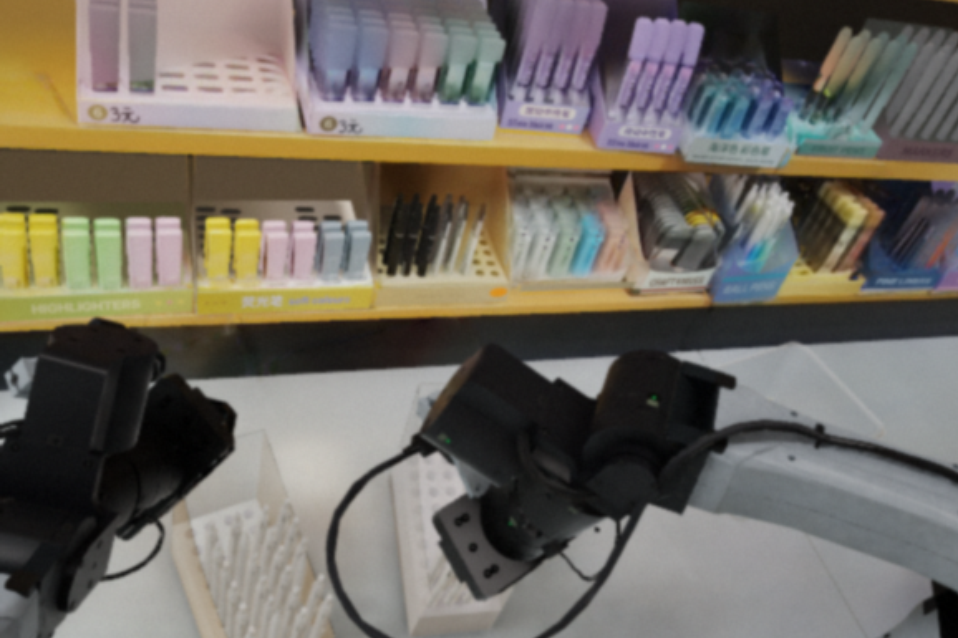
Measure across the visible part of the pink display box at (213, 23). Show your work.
True span ≈ 19.3 cm
Opposite edges: (76, 17), (293, 27)
Span in the image = √((293 − 76)² + (27 − 17)²) = 217 px
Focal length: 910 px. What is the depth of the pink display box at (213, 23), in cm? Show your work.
Depth = focal length × true span ÷ span in the image = 910 × 19.3 ÷ 217 = 80.9 cm
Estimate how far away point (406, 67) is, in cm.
82.1
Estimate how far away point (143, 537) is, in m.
0.828
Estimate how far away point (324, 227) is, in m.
0.897
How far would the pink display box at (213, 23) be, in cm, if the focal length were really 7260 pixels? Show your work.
Depth = focal length × true span ÷ span in the image = 7260 × 19.3 ÷ 217 = 645.7 cm
